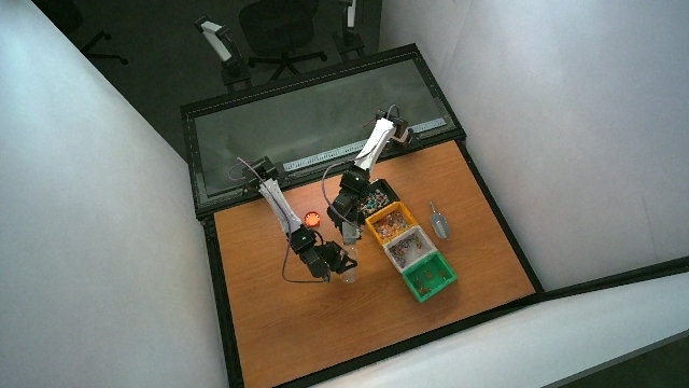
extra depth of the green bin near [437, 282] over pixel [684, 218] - 1.8 ft
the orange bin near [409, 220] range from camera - 4.4 ft
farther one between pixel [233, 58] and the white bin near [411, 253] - pixel [233, 58]
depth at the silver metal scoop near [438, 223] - 4.4 ft
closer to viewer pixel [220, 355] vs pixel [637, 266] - pixel [637, 266]
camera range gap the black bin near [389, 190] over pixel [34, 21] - 2.0 ft
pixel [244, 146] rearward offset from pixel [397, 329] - 1.1 ft
